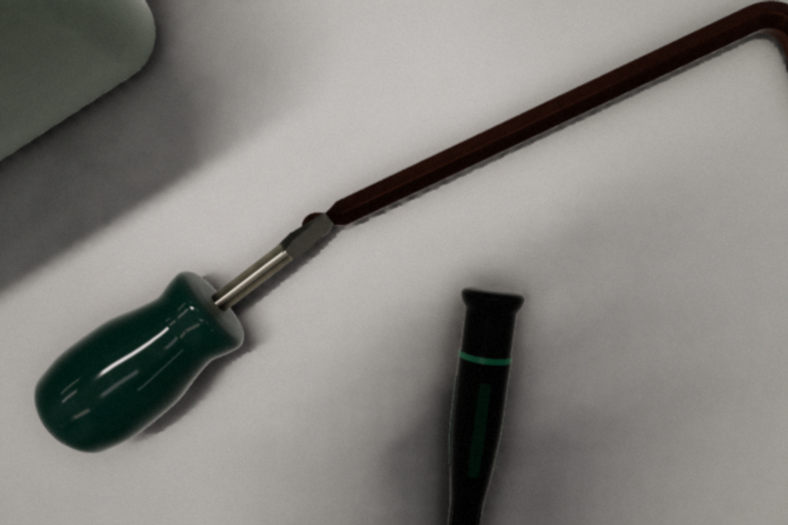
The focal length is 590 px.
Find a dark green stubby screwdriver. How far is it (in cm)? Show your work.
Location: (113, 392)
Opposite edges: (48, 431), (331, 219)
Span in pixels = √((331 - 48)² + (431 - 219)²) = 354 px
True span ≈ 9.7 cm
Distance from the camera = focal length · true span / span in pixels = 590 · 9.7 / 354 = 16.2 cm
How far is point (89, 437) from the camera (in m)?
0.162
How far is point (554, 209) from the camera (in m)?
0.185
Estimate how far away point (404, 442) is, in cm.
19.2
